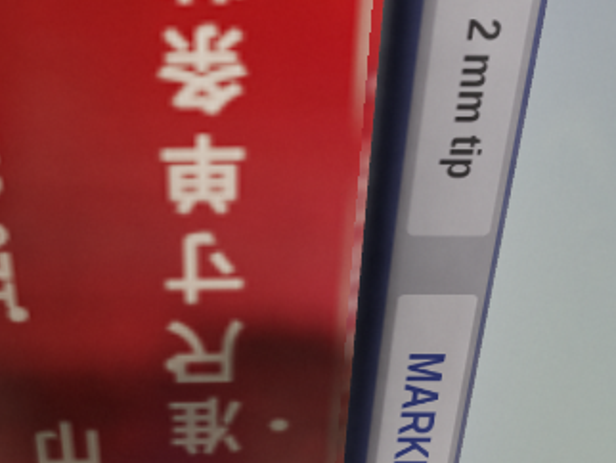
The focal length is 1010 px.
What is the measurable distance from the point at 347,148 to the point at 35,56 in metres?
0.04

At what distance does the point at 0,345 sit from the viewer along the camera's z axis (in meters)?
0.14

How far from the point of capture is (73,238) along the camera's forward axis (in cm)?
12.6

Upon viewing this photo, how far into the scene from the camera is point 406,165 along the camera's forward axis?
0.14m

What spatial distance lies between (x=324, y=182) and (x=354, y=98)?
1.2 cm

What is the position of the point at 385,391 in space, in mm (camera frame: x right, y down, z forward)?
(12, 26, 169)

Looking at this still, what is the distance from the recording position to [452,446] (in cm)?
17.8

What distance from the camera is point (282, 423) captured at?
0.15 meters

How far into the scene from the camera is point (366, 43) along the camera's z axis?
0.12m

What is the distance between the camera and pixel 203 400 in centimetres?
14.4

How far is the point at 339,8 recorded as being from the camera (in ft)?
0.37

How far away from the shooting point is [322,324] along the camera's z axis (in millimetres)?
138

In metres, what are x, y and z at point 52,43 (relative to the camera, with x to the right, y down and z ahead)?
(-0.029, -0.021, 0.111)

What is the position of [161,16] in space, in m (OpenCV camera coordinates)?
(-0.016, -0.024, 0.111)

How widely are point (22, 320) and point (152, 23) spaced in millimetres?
46
